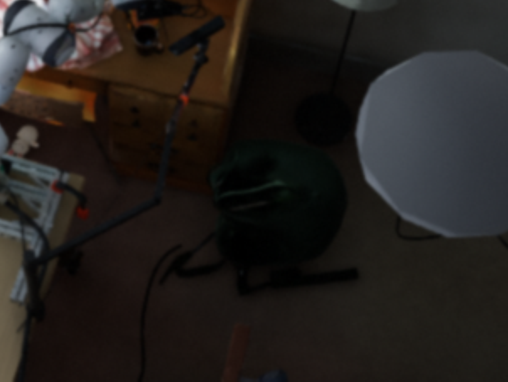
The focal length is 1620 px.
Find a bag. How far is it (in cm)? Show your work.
Location: (268, 182)
Opposite edges: (240, 139), (259, 289)
Size in the image = √((259 − 240)² + (289 − 139)²) = 151 px
Physical size ≈ 51.4 cm
Depth = focal length × physical size ÷ size in the image = 1620 × 51.4 ÷ 151 = 551.4 cm
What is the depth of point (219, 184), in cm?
513.3
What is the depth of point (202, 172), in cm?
534.0
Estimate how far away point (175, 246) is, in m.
5.410
